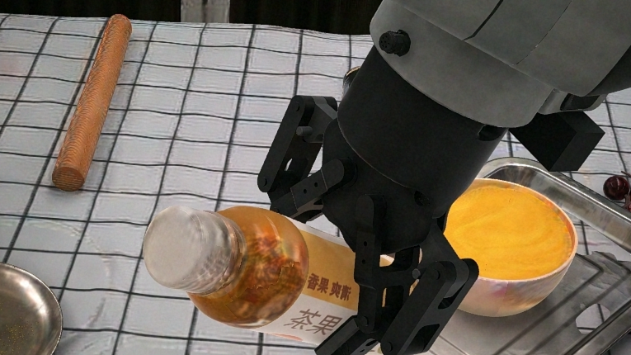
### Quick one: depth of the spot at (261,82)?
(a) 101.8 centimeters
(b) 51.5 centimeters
a

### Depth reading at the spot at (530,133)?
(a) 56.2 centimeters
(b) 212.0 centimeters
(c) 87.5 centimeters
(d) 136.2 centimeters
a

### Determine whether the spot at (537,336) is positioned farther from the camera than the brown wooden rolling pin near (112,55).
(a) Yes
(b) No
b

